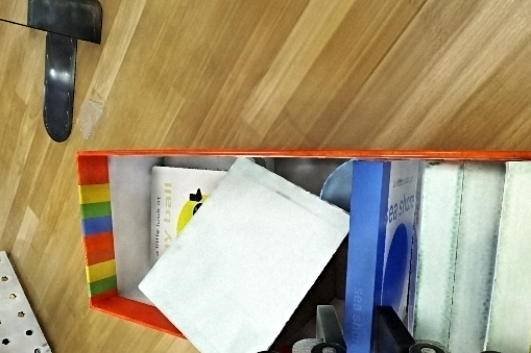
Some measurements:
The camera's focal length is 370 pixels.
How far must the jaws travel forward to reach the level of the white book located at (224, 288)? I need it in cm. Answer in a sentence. Along the gripper's pointing direction, the white book located at (224, 288) lies ahead of the fingertips by 3.4 cm.
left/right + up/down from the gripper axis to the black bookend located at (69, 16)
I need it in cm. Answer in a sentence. The sideways and vertical offset from the gripper's axis to the black bookend located at (69, 16) is 23.8 cm to the left and 20.3 cm up.
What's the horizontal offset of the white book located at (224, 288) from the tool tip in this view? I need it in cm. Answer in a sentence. The sideways correction needed to align the end effector with the white book located at (224, 288) is 6.3 cm to the left.
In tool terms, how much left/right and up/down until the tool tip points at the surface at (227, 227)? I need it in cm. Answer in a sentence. The lateral and vertical move bringing the gripper in line with the surface at (227, 227) is 6.4 cm to the left and 3.4 cm up.
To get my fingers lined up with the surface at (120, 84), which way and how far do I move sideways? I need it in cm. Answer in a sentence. To line the gripper up with the surface at (120, 84), it needs to move 18.2 cm to the left.
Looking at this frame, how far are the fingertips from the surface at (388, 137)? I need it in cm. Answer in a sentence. Right now, the surface at (388, 137) is 12.6 cm from the gripper tips.
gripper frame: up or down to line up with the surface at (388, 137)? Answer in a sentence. In the end effector's frame, pointing straight at the surface at (388, 137) requires the gripper to move up.
